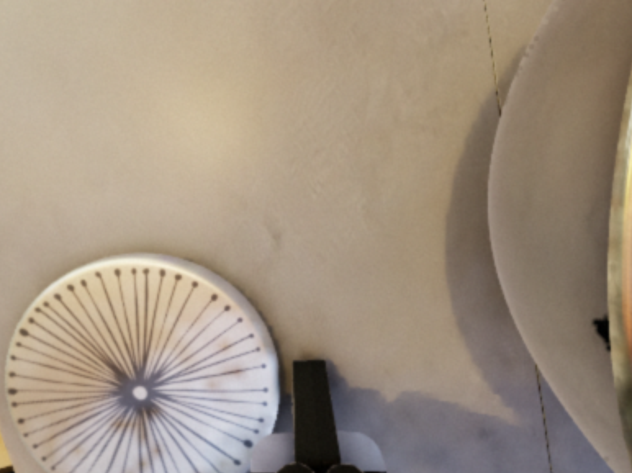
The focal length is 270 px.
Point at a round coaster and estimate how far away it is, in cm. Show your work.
Position in the image: (95, 367)
Edges: (4, 382), (279, 382)
Span in the image = 279 - 4 = 275 px
Physical span: about 10.3 cm
Depth = focal length * physical span / span in the image = 270 * 10.3 / 275 = 10.1 cm
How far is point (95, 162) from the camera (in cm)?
10.3
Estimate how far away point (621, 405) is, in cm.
3.0
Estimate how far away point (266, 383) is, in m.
0.102
